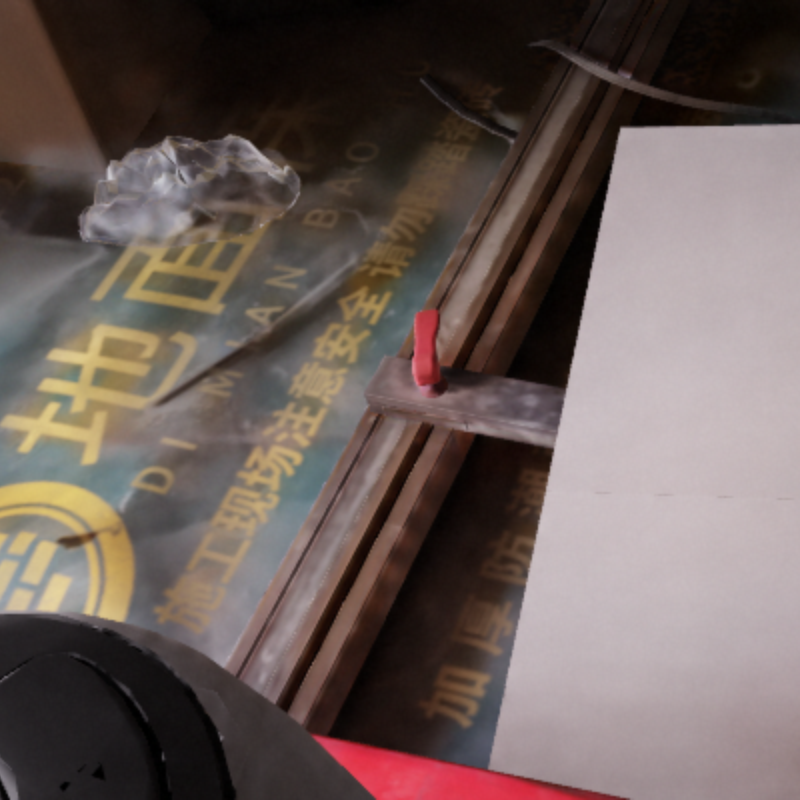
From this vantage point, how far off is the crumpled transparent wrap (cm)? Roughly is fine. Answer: From where the picture was taken, the crumpled transparent wrap is about 104 centimetres away.
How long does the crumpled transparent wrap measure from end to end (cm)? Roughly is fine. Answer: The real-world length of the crumpled transparent wrap comes to approximately 14 centimetres.
